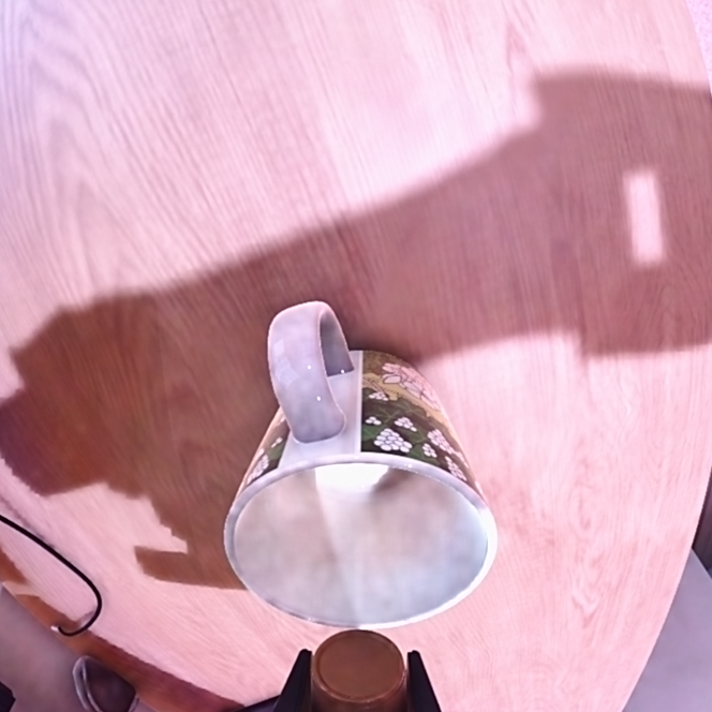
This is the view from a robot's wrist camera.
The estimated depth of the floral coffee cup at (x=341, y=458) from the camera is 102mm.
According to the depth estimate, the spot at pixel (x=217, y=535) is 224mm from the camera.
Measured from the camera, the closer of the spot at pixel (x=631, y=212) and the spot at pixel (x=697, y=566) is the spot at pixel (x=631, y=212).
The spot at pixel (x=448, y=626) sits 259mm from the camera.
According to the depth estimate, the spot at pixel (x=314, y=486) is 187mm from the camera.
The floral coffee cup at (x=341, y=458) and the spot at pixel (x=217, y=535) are 163mm apart.
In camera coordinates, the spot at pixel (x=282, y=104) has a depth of 139mm.
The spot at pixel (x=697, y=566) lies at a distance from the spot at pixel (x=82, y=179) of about 1809mm.
